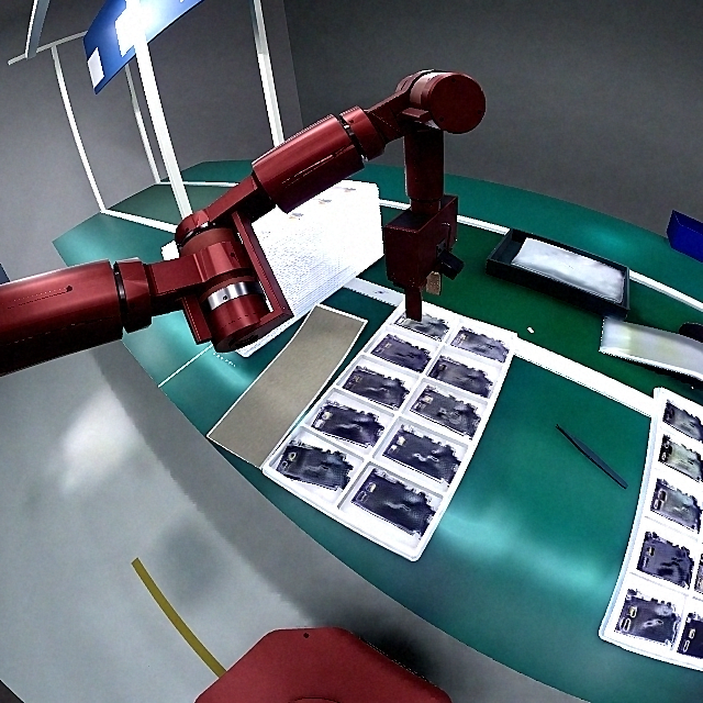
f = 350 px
- Determine whether the white tray near (357, 519) or the white rail near (539, 358) is closer to the camera. Tell me briefly.
- The white tray sits closer.
- how far away is pixel (291, 414) from the camera in this shot
Tell me briefly.
- It's 0.495 meters away.
- In this picture, how far from the camera is pixel (258, 586)? Tell me briefly.
- 0.926 meters from the camera.
- Is the gray sheet near (341, 330) farther from the camera than pixel (363, 167)? (Y/N)
- Y.
- camera to pixel (216, 301) distance pls
Tell me briefly.
- Pixel (216, 301) sits about 0.297 meters away.
- Out of pixel (370, 692) and pixel (423, 544), which one is the farther away? Tell me briefly.
- Pixel (370, 692) is the more distant one.
- how far between the white tray near (357, 519) and the gray sheet near (341, 330)
Tell me briefly.
- About 0.331 meters.
- Measure the straight-line distance from the white rail near (539, 358) to pixel (216, 301). Tell me briefly.
- I'd say 0.485 meters.
